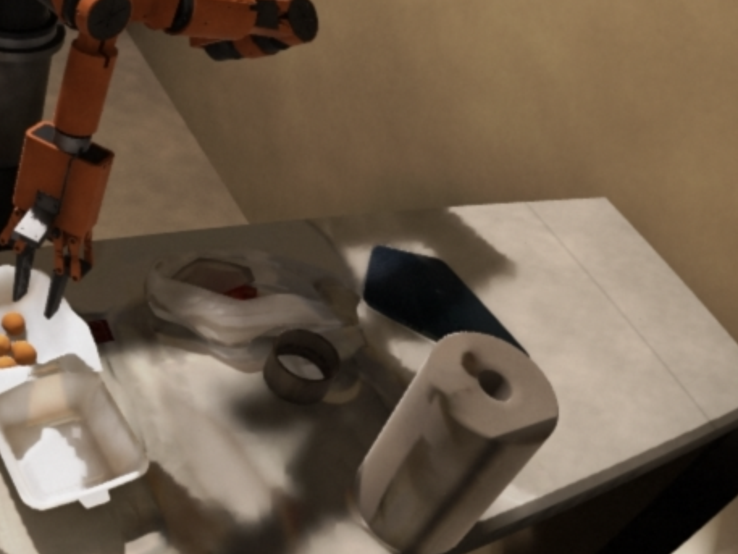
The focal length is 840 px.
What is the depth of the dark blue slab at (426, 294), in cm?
124.3
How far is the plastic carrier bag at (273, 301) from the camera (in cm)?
105.5
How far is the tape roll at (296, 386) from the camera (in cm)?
107.2
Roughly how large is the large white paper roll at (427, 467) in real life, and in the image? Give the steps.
Actual size ≈ 25.3 cm
Edge pixels: (374, 532), (522, 354)
Apparent size = √((522 − 374)² + (532 − 354)²) = 231 px
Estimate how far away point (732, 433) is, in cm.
150.0
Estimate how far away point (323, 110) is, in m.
2.475
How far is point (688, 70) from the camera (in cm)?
145.8
